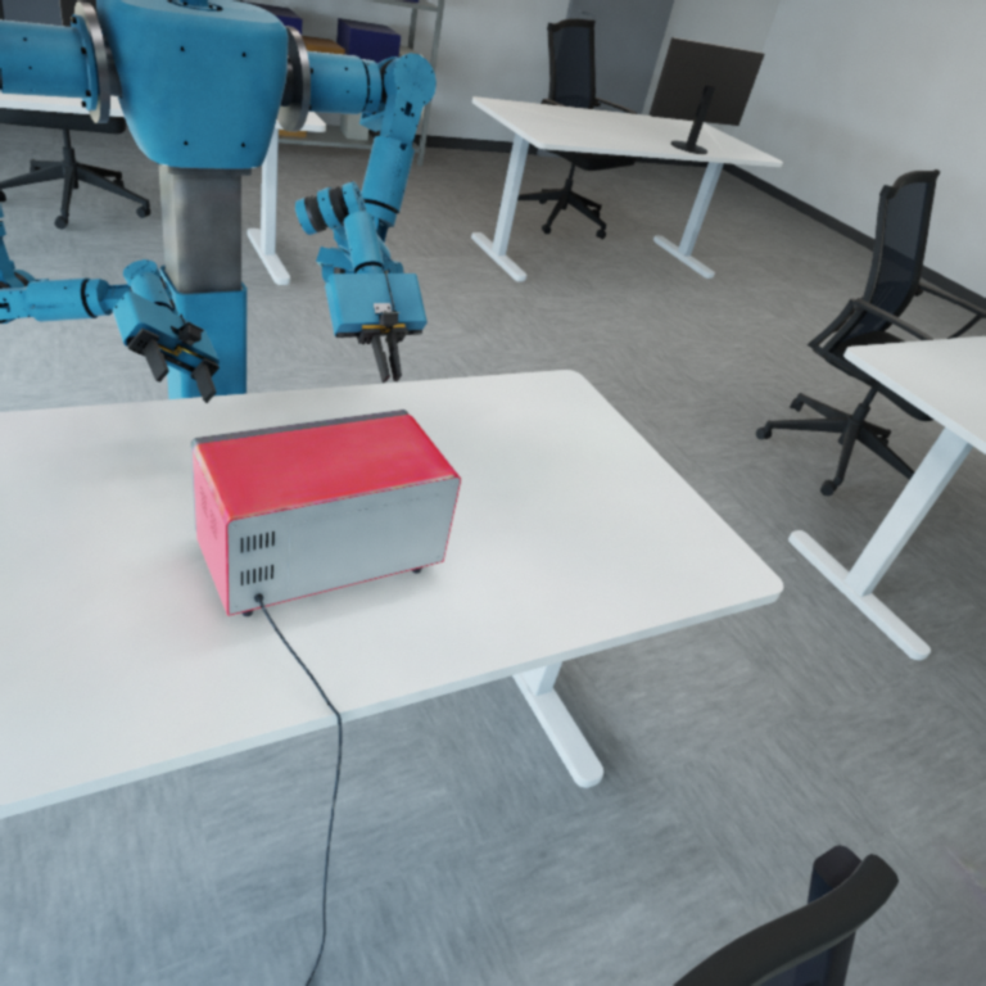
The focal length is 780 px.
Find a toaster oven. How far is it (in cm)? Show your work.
Pixel: (370, 489)
Edge pixels: (195, 530), (458, 494)
Apparent span = sqrt((458 - 195)**2 + (530 - 494)**2) = 265 px
Real span ~ 37.2 cm
Depth = focal length * real span / apparent span = 780 * 37.2 / 265 = 109.5 cm
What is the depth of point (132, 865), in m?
1.487
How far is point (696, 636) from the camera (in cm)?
228.0
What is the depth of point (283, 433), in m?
1.105
